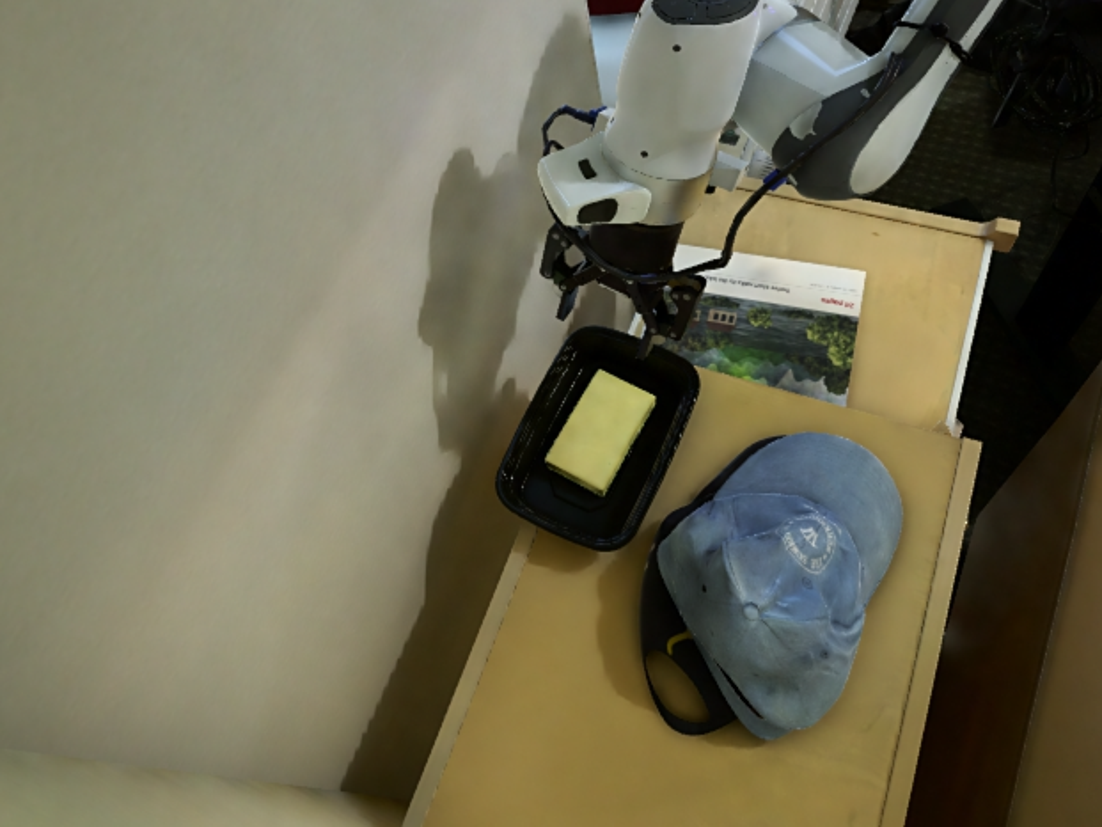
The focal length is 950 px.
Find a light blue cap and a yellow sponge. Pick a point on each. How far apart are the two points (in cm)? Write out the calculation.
Light blue cap: pixel (779, 620), depth ≈ 76.7 cm
Yellow sponge: pixel (586, 433), depth ≈ 96.9 cm
Offset in the image plane ≈ 18.5 cm
Depth offset = 96.9 - 76.7 = 20.2 cm
Distance = √(offset in the image plane² + depth offset²) = √(18.5² + 20.2²) = 27.4 cm
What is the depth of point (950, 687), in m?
1.244
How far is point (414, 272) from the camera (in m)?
0.805
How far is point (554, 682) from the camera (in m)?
0.889
